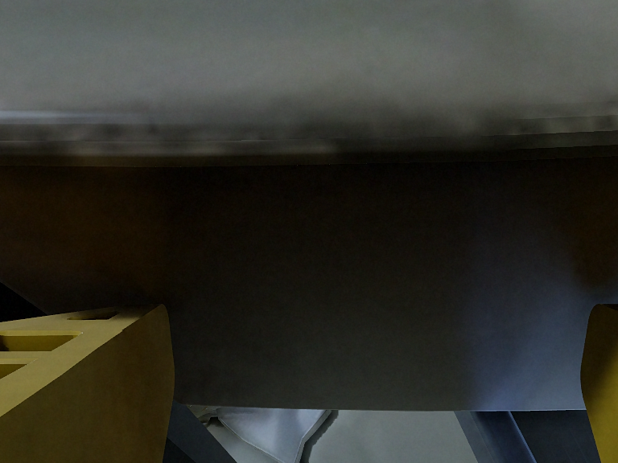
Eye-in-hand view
Estimate the camera's range to pixel (445, 446). [centimeters] Answer: The depth of pixel (445, 446) is 87.3 centimetres.
Which is nearest the camera out of pixel (256, 414) and pixel (565, 272)? Answer: The nearer to the camera, of pixel (256, 414) and pixel (565, 272), is pixel (565, 272).
Could you tell me how far apart pixel (30, 26) and pixel (445, 446) really are in centimeters? Answer: The Euclidean distance from pixel (30, 26) to pixel (445, 446) measures 88.2 centimetres.
Pixel (30, 26) vs pixel (557, 399): is the first one nearer the camera? Return a boolean. Answer: True
Which has the larger distance to the camera, pixel (459, 367) or pixel (475, 128)? Answer: Of pixel (459, 367) and pixel (475, 128), the more distant from the viewpoint is pixel (459, 367).
